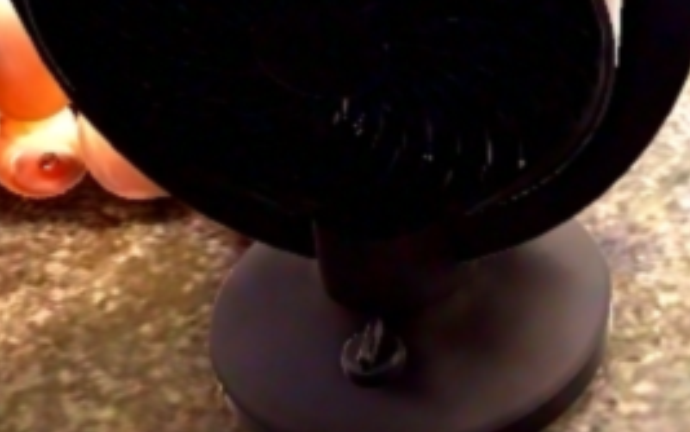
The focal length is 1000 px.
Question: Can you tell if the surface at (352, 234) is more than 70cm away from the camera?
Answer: nope

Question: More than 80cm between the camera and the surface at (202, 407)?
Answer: nope

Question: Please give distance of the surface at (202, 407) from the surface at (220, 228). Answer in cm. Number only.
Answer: 13.3

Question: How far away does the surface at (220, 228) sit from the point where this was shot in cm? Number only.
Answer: 56.6

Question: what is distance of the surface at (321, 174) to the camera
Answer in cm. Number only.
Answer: 43.6

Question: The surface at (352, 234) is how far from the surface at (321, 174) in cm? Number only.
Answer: 3.9

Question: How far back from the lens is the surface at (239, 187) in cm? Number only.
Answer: 42.4

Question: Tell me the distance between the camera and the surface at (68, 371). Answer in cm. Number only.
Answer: 49.7

